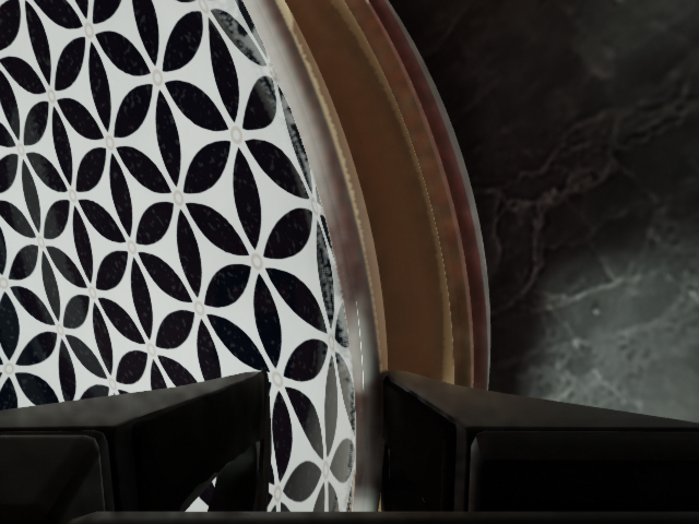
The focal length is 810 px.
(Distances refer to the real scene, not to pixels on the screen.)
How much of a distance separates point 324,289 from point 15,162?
118mm

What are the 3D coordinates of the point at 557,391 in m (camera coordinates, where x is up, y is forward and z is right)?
(-0.026, 0.159, 0.041)

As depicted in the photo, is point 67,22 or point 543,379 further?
point 67,22

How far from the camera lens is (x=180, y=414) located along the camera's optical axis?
0.07 metres

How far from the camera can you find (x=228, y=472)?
0.12 m

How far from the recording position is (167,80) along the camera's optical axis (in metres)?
0.17

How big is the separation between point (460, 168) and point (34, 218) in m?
0.14

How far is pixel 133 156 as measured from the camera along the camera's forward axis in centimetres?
18.6

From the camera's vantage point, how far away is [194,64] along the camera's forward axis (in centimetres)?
16.4

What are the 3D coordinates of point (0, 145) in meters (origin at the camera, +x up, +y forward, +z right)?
(0.033, 0.226, -0.098)

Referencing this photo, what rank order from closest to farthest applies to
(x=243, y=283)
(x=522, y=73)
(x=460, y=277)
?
(x=460, y=277) < (x=522, y=73) < (x=243, y=283)

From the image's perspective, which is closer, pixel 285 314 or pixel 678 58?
pixel 678 58

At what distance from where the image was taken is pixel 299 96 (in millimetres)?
103

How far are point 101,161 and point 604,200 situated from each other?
119 millimetres

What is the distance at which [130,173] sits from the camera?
0.19m

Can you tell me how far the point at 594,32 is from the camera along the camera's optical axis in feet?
0.45

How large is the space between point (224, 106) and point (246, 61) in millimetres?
14
